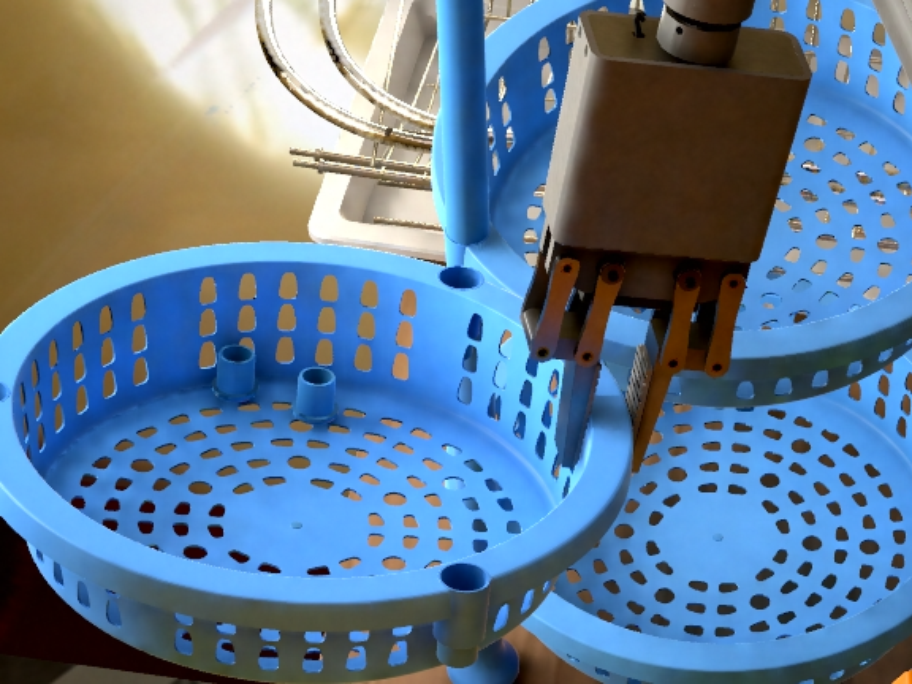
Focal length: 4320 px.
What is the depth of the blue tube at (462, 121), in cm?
201.6
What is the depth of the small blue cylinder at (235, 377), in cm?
208.3
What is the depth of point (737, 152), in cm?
184.8
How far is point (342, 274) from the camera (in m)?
2.017
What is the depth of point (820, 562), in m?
2.328
